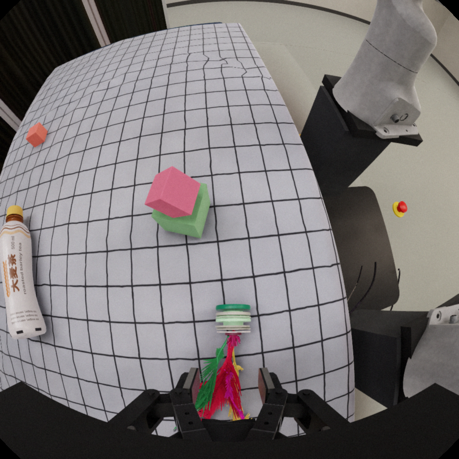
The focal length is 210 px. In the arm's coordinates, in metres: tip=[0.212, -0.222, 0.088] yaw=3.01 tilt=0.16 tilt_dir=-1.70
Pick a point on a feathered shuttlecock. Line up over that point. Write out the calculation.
Feathered shuttlecock: pixel (230, 315)
Where the gripper would land: (228, 363)
Offset right in the image ~ 0.001 m
Offset up in the image ~ 0.054 m
Image right, in the arm's axes = (cos(yaw), sin(yaw)) = (cos(3.01), sin(3.01)) = (-0.991, 0.131)
Image up, in the arm's axes = (-sin(yaw), cos(yaw)) = (-0.131, -0.991)
Move = offset right * image right + offset up * image up = 0.001 * (-0.991, 0.131) + 0.054 * (-0.131, -0.991) = (-0.008, -0.053) m
New position = tip + move = (0.212, -0.222) + (-0.008, -0.053) = (0.204, -0.275) m
Distance to move = sqrt((-0.008)**2 + (-0.053)**2) = 0.054 m
Lined up before moving (within 0.02 m)? 0.054 >= 0.02, so no
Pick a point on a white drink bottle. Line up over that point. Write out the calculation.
White drink bottle: pixel (18, 290)
Where the gripper would land: (228, 363)
Offset right in the image ~ -0.300 m
Offset up in the image ~ 0.049 m
Image right, in the arm's axes = (cos(yaw), sin(yaw)) = (cos(3.01), sin(3.01)) = (-0.991, 0.131)
Image up, in the arm's axes = (-sin(yaw), cos(yaw)) = (-0.131, -0.991)
Move = offset right * image right + offset up * image up = -0.300 * (-0.991, 0.131) + 0.049 * (-0.131, -0.991) = (0.291, -0.088) m
New position = tip + move = (0.212, -0.222) + (0.291, -0.088) = (0.503, -0.310) m
Distance to move = sqrt(0.291**2 + (-0.088)**2) = 0.304 m
Lined up before moving (within 0.02 m)? 0.304 >= 0.02, so no
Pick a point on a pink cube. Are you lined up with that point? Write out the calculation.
Pink cube: pixel (177, 188)
Where the gripper would land: (228, 363)
Offset right in the image ~ -0.046 m
Offset up in the image ~ 0.167 m
Image right, in the arm's axes = (cos(yaw), sin(yaw)) = (cos(3.01), sin(3.01)) = (-0.991, 0.131)
Image up, in the arm's axes = (-sin(yaw), cos(yaw)) = (-0.131, -0.991)
Move = offset right * image right + offset up * image up = -0.046 * (-0.991, 0.131) + 0.167 * (-0.131, -0.991) = (0.024, -0.172) m
New position = tip + move = (0.212, -0.222) + (0.024, -0.172) = (0.236, -0.394) m
Distance to move = sqrt(0.024**2 + (-0.172)**2) = 0.174 m
Lined up (within 0.02 m)? 0.174 >= 0.02, so no
